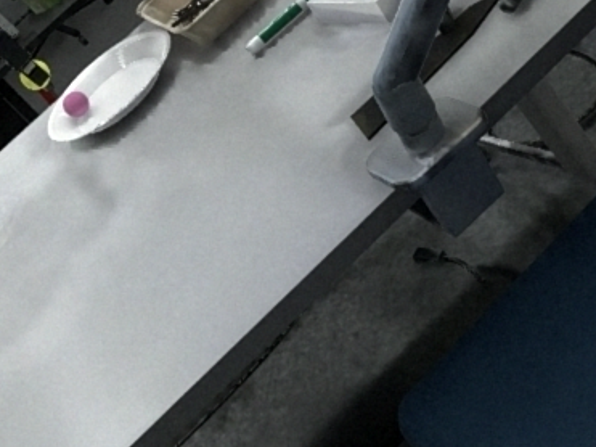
how far behind the spot at pixel (x=426, y=190), depth-wise, is the spot at pixel (x=522, y=142)? Use cm. Roughly is fine. Answer: around 101 cm
Is the spot at pixel (x=402, y=137) more in the foreground than the white plate at (x=113, y=94)? Write 1 for yes and 0 for no. Answer: 1
How far apart are the spot at pixel (x=529, y=364) and the spot at pixel (x=426, y=190) in real space, point to point? Use cm. Roughly is fine. Answer: around 27 cm
